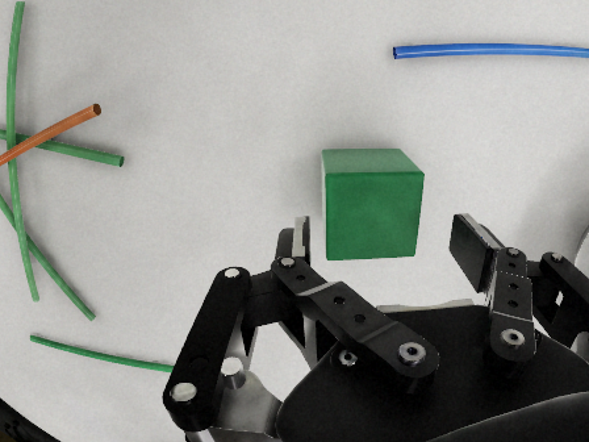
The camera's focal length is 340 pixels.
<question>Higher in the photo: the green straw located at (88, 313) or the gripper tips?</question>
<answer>The gripper tips.</answer>
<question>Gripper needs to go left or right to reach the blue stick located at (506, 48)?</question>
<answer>Right.</answer>
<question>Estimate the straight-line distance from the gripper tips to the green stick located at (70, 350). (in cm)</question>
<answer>About 34.0 centimetres.</answer>
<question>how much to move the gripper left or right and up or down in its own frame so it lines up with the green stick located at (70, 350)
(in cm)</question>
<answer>Left 29.2 centimetres, then down 16.7 centimetres.</answer>
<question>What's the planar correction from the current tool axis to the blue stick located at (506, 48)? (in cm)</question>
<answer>Right 8.7 centimetres, then up 9.8 centimetres.</answer>
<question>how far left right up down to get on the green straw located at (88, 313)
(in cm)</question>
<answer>Left 23.7 centimetres, then down 10.9 centimetres.</answer>
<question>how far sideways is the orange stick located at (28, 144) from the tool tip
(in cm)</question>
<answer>Left 22.3 centimetres.</answer>
